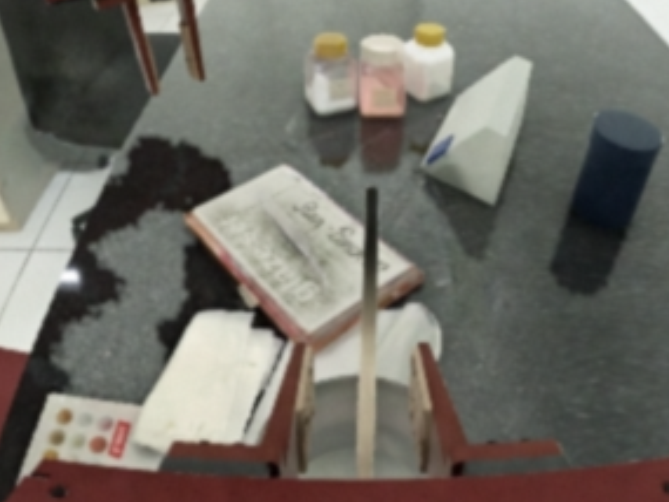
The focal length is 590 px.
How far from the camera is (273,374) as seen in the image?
332mm

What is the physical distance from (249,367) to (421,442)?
7.51 inches

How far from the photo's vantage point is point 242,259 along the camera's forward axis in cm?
38.3

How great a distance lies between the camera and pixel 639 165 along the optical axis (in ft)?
1.20

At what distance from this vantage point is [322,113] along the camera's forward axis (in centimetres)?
52.1

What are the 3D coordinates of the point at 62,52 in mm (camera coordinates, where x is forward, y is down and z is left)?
(1090, -406, 566)

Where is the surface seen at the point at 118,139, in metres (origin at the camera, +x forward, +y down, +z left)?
(1.139, -0.225, 0.441)

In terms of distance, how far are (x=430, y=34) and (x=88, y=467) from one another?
0.47 meters

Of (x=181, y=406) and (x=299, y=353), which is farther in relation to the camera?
(x=181, y=406)

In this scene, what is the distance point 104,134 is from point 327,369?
977mm

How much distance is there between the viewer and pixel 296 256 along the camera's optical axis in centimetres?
38.3

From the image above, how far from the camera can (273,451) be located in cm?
12.3

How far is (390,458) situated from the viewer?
9.69 inches

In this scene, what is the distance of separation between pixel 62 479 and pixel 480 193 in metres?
0.38

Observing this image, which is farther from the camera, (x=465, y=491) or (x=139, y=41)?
(x=139, y=41)

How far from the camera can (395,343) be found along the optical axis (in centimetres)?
32.3

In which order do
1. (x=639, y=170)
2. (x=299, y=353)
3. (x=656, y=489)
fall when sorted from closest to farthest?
(x=656, y=489), (x=299, y=353), (x=639, y=170)
